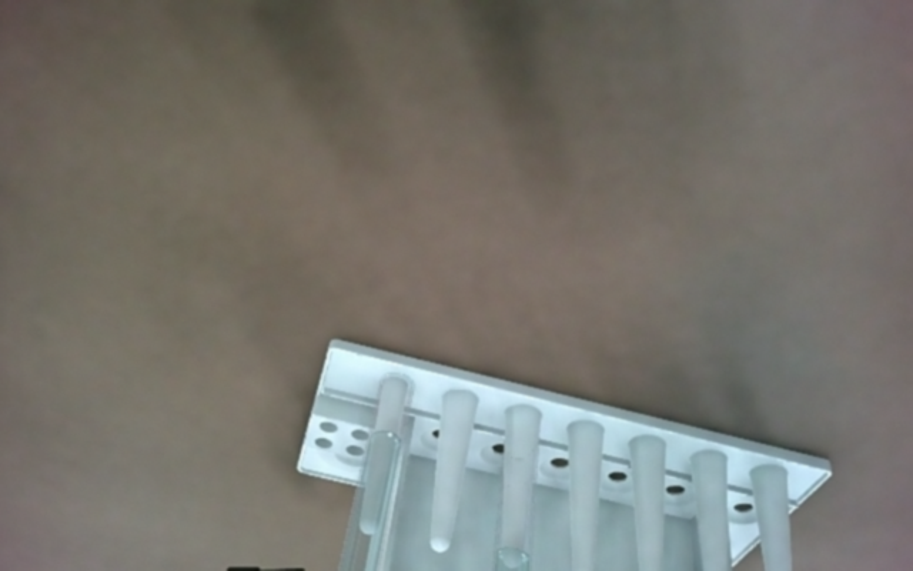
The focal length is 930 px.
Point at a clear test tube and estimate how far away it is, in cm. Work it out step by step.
Location: (375, 498)
Endpoints: (359, 469), (396, 477)
Size in pixels = √((396 - 359)² + (477 - 469)²) = 38 px
Real size ≈ 1.4 cm
Depth = focal length × real size / size in pixels = 930 × 1.4 / 38 = 34.3 cm
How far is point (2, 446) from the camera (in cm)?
47.8
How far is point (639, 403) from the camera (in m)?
0.392
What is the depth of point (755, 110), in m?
0.280
